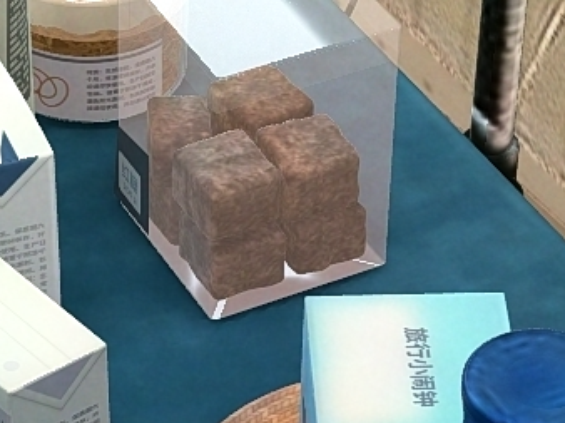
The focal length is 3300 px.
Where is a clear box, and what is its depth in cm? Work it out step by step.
Location: (291, 173)
Opposite edges: (115, 156), (390, 173)
Apparent size = sqrt((390 - 115)^2 + (173 - 156)^2) = 276 px
Real size ≈ 11.1 cm
Depth = focal length * real size / apparent size = 3300 * 11.1 / 276 = 132.7 cm
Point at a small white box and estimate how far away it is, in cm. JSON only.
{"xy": [15, 361], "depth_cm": 110.4}
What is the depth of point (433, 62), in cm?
242.2
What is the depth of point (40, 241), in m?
1.180
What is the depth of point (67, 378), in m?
1.109
